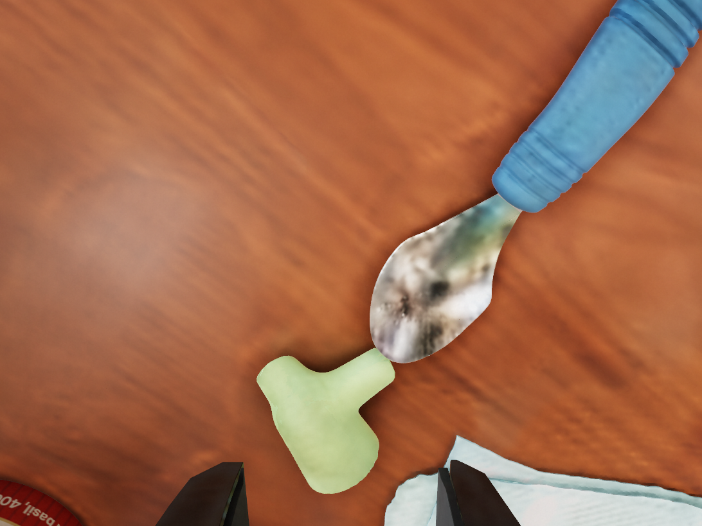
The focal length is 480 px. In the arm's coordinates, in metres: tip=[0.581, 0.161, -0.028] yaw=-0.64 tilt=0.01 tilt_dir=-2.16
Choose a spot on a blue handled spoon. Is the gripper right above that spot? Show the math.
Blue handled spoon: at (612, 98)
Where the gripper would land: (344, 472)
Error right in the image ≈ 0.063 m
Error up in the image ≈ 0.101 m
Image right, in the arm's axes = (cos(yaw), sin(yaw)) = (cos(-0.64), sin(-0.64)) = (0.802, -0.597)
Image up, in the arm's axes = (-sin(yaw), cos(yaw)) = (0.597, 0.802)
Move = error right · image right + error up · image up = 0.063 · (0.802, -0.597) + 0.101 · (0.597, 0.802) = (0.111, 0.043) m
Goal = tip + move = (0.581, 0.161) + (0.111, 0.043) = (0.692, 0.204) m
Length of the move = √(0.111² + 0.043²) = 0.119 m
Lined up (within 0.02 m)? 0.119 ≥ 0.02, so no
